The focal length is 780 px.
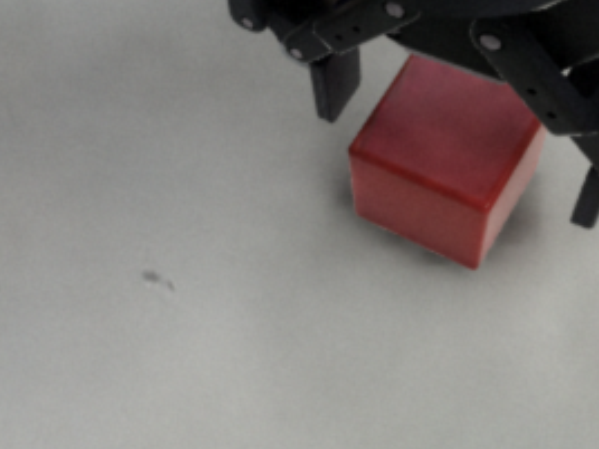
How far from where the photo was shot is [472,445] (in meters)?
0.272

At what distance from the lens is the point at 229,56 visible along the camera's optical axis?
35.4cm

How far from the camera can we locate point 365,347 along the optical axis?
290 mm

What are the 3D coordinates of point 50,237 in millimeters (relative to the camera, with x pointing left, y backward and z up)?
(107, -324, -6)

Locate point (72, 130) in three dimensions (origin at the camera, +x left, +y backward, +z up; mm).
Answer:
(104, -347, 43)

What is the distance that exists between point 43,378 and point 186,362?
58mm

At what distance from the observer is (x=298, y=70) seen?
346mm

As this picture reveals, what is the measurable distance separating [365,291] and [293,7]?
108mm

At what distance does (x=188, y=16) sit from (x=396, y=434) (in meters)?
0.211

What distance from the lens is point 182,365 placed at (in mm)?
294

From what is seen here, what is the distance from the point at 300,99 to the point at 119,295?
0.114 m

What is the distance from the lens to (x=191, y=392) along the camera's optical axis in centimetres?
28.9

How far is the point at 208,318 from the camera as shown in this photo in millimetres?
301

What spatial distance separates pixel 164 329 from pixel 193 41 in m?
0.140

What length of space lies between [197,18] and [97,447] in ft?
0.656

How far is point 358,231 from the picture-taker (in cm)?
31.0

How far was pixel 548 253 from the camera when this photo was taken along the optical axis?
0.978 feet

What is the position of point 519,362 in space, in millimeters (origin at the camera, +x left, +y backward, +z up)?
(-73, -282, -47)
